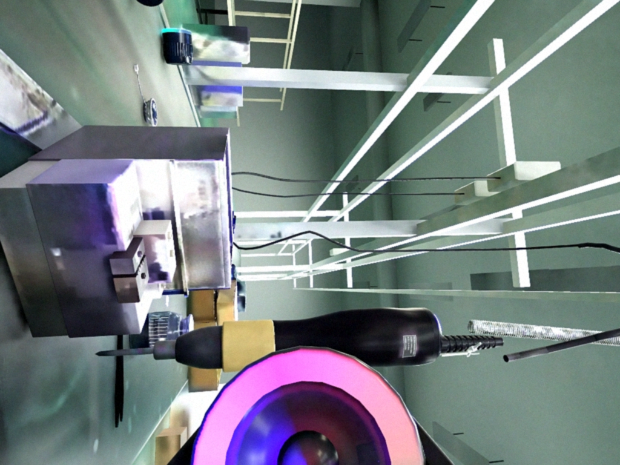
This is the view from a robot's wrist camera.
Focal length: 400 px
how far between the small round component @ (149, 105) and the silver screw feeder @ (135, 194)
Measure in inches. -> approximately 16.3 inches
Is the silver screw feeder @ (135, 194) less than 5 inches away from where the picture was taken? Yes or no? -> no
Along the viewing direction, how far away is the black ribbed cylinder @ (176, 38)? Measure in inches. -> approximately 31.5 inches
